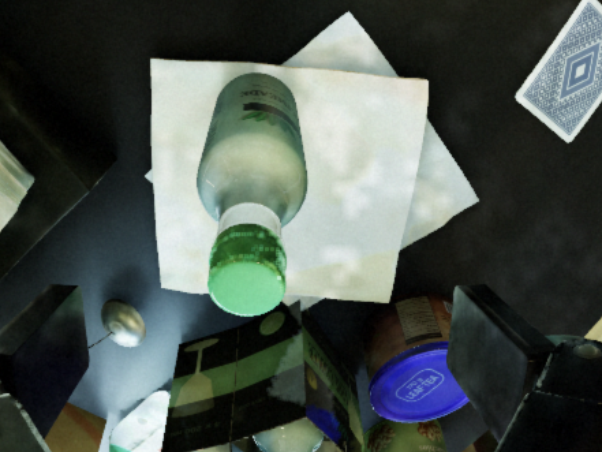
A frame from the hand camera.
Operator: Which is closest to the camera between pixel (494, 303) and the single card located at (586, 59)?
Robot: pixel (494, 303)
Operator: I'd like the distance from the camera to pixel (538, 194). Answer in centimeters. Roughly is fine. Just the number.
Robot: 36
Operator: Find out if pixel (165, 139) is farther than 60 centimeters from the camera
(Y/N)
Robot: N.
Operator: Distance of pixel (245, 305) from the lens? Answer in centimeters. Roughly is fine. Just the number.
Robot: 17
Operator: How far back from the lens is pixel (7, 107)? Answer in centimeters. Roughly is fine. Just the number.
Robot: 26
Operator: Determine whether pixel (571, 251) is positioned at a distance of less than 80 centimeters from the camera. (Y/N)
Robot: Y.
